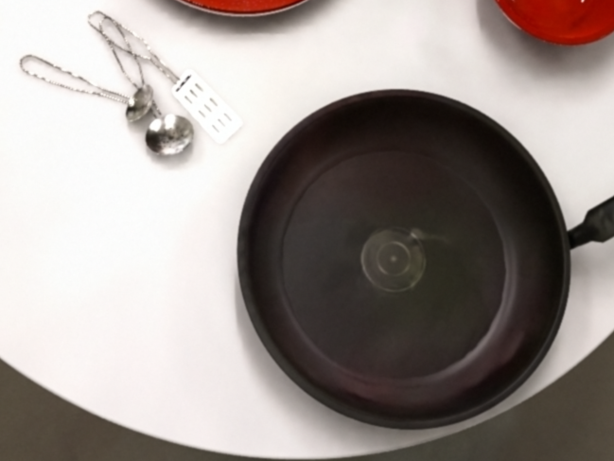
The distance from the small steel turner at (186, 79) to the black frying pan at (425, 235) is 27.3cm.
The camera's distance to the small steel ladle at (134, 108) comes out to 104.0cm.
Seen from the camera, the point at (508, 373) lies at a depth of 101.5cm.
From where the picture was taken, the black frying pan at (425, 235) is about 106.2cm away.
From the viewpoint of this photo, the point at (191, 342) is 101.5cm away.
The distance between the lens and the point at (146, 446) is 170.6cm.
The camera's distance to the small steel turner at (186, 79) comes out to 105.1cm.
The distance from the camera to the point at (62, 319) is 100.0cm.
